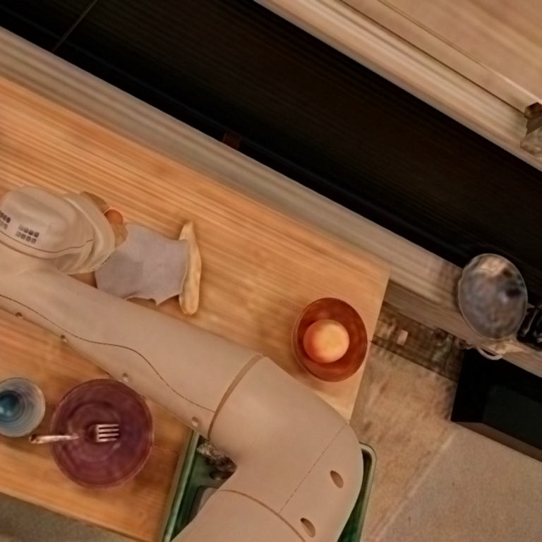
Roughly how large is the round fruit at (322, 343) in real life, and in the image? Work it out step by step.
True size ≈ 7.7 cm
Endpoints: (310, 357), (341, 325)
Size in pixels = sqrt((341 - 310)^2 + (357 - 325)^2) = 45 px
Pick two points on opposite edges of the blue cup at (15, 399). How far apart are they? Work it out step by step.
True size ≈ 8.2 cm
Endpoints: (15, 377), (15, 436)
Size in pixels = 436 - 377 = 59 px
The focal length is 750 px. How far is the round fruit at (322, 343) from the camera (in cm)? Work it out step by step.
Distance = focal length * true size / size in pixels = 750 * 7.7 / 45 = 128.3 cm
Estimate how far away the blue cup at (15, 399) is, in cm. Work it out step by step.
Distance = focal length * true size / size in pixels = 750 * 8.2 / 59 = 104.2 cm
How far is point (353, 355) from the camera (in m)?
1.308
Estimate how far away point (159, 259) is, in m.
1.224
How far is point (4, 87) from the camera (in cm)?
119.8
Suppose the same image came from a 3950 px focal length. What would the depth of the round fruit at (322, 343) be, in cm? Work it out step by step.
Distance = focal length * true size / size in pixels = 3950 * 7.7 / 45 = 675.9 cm
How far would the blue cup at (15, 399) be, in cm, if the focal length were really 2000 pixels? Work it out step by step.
Distance = focal length * true size / size in pixels = 2000 * 8.2 / 59 = 278.0 cm
